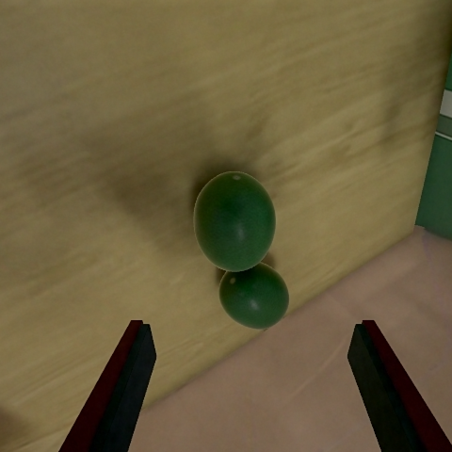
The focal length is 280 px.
### Does the green lime seen at (239, 214) surpass 83 mm in width?
[A] Yes [B] No
[B] No

